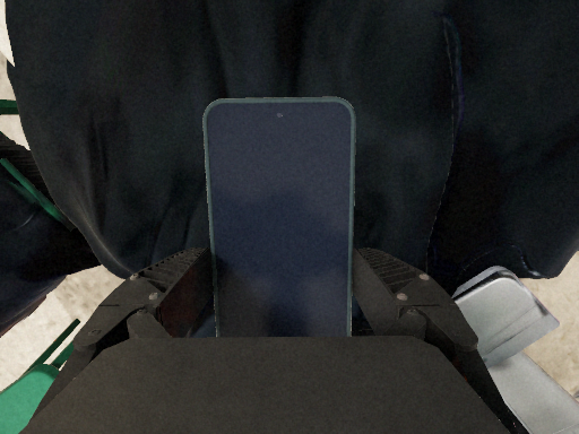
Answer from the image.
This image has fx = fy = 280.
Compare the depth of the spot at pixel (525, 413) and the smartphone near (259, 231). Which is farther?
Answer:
The spot at pixel (525, 413).
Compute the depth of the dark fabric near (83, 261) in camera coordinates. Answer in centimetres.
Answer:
Approx. 59.0 centimetres.
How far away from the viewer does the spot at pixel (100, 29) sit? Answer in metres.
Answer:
Approx. 0.214 metres.
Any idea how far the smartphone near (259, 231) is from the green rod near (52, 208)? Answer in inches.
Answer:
Approx. 23.4 inches.
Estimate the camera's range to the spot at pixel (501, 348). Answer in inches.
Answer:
Approx. 9.4 inches.
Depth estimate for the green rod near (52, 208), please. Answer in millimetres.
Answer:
Approx. 541 millimetres.
